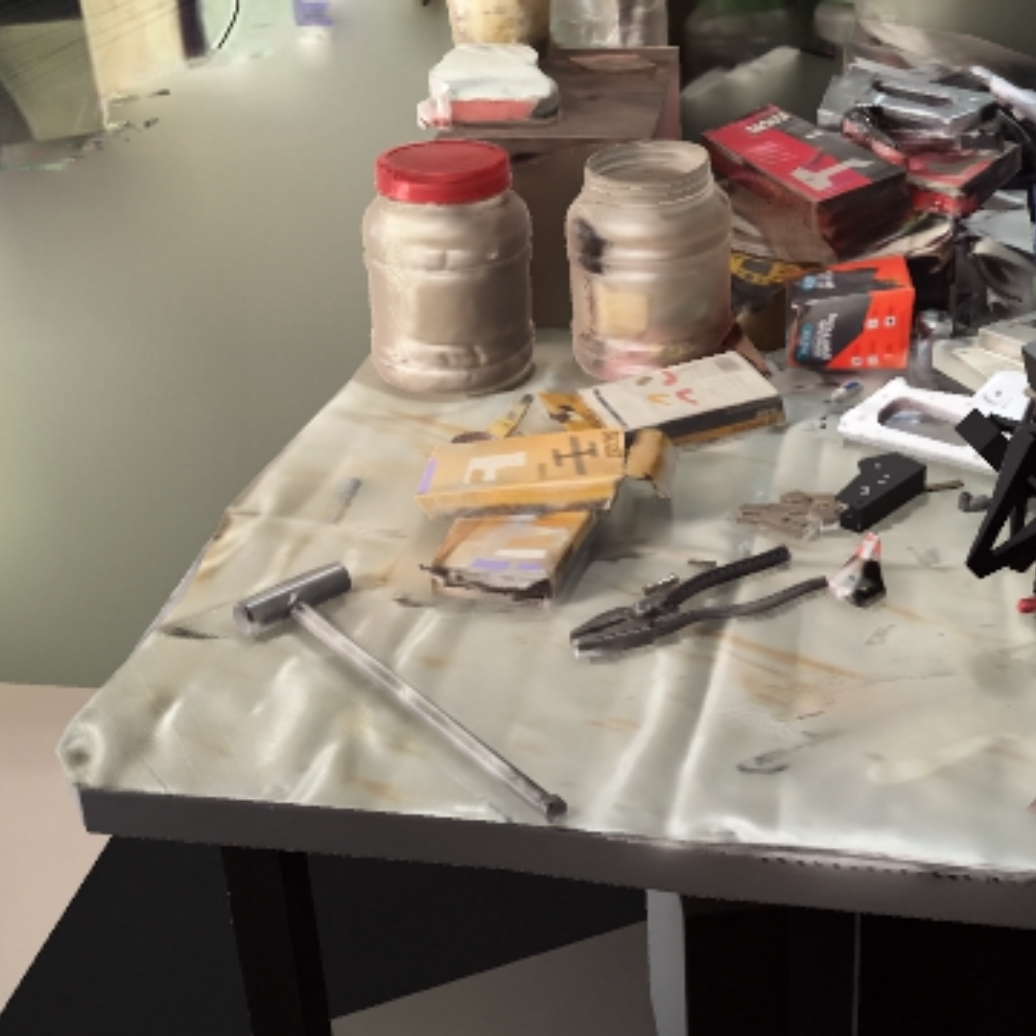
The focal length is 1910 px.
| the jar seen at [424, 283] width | 0.15m |
